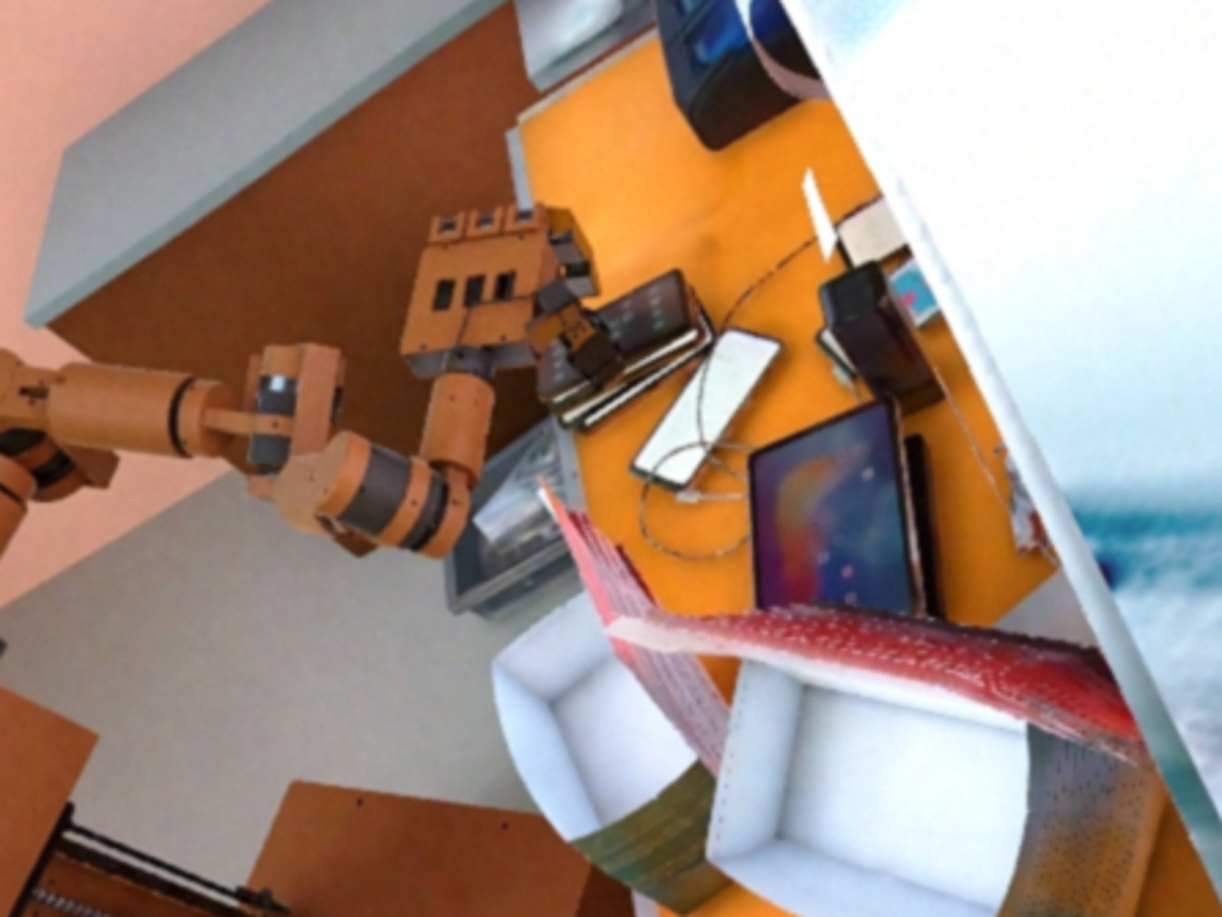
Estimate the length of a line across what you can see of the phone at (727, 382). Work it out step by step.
Physical size ≈ 10.3 cm
Edges: (700, 423), (759, 335)
Apparent size = √((759 − 700)² + (423 − 335)²) = 106 px
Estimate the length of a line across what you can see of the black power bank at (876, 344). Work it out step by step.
Physical size ≈ 6.1 cm
Edges: (848, 361), (913, 323)
Apparent size = √((913 − 848)² + (361 − 323)²) = 75 px
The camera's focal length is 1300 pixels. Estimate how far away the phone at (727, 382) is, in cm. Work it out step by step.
Distance = focal length × physical size ÷ apparent size = 1300 × 10.3 ÷ 106 = 126.3 cm
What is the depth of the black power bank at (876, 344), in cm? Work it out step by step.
Distance = focal length × physical size ÷ apparent size = 1300 × 6.1 ÷ 75 = 105.7 cm
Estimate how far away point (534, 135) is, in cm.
163.3
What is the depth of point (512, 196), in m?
2.185
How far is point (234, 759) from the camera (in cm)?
263.3
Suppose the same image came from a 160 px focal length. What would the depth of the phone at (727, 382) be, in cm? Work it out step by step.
Distance = focal length × physical size ÷ apparent size = 160 × 10.3 ÷ 106 = 15.5 cm
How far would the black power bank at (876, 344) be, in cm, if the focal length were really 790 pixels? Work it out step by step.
Distance = focal length × physical size ÷ apparent size = 790 × 6.1 ÷ 75 = 64.3 cm
